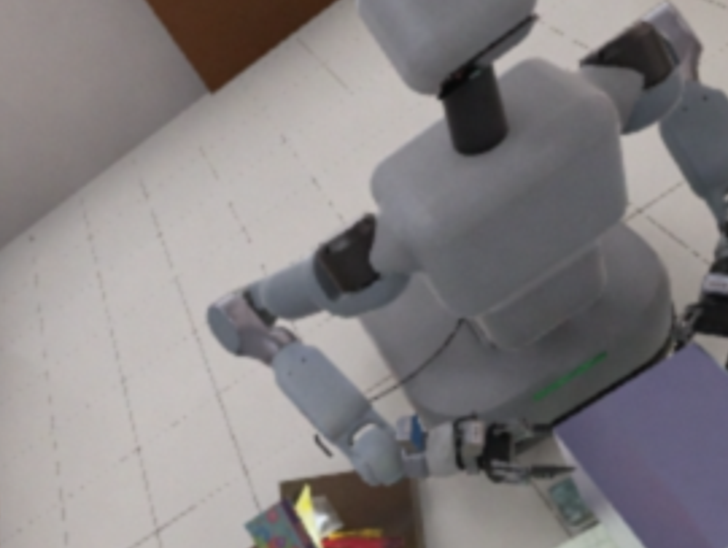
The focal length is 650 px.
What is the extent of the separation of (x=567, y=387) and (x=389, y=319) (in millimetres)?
403

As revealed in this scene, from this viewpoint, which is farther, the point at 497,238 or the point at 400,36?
the point at 497,238

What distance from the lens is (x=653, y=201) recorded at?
66.65 inches

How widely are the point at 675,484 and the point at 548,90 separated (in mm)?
515

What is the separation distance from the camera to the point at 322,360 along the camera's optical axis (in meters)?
1.095

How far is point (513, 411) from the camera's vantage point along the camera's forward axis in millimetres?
1257

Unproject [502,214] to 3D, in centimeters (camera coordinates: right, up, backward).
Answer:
(17.3, 6.9, -84.9)

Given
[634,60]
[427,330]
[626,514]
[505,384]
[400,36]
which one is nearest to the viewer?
[400,36]

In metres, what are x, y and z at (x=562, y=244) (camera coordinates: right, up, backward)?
(0.272, 0.035, -0.932)

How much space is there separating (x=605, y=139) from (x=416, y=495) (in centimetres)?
88.7

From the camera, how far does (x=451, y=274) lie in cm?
88.2

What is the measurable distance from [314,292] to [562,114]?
39.3 centimetres

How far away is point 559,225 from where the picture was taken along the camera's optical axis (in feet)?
2.973

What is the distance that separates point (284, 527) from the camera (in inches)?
51.88

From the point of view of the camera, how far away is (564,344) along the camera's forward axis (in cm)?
125.4

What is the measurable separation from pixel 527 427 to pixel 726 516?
285mm

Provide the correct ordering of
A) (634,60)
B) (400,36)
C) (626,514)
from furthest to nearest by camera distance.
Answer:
(634,60), (626,514), (400,36)

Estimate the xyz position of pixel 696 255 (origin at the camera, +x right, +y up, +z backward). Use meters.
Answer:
(0.753, 0.033, -1.551)

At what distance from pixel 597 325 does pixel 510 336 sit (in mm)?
286

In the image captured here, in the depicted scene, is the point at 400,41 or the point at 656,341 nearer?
the point at 400,41

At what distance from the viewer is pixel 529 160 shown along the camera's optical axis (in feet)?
2.737

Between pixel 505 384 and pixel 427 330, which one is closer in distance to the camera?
pixel 505 384

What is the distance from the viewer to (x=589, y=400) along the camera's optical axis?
1.339 m
